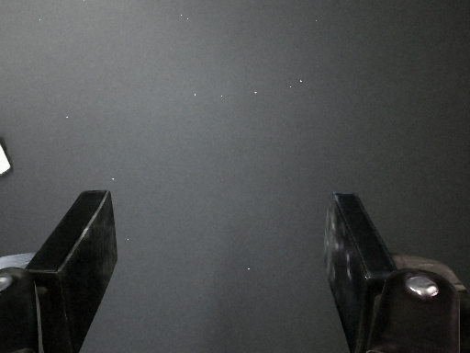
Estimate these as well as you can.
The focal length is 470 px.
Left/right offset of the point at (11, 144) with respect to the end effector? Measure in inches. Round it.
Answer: Left by 4 in
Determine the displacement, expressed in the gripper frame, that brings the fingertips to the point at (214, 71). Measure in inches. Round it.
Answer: Left by 0 in, then up by 1 in, then forward by 4 in
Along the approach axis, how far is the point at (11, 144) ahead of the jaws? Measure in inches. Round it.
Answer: 4 in
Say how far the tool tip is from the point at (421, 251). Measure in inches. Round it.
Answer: 4 in
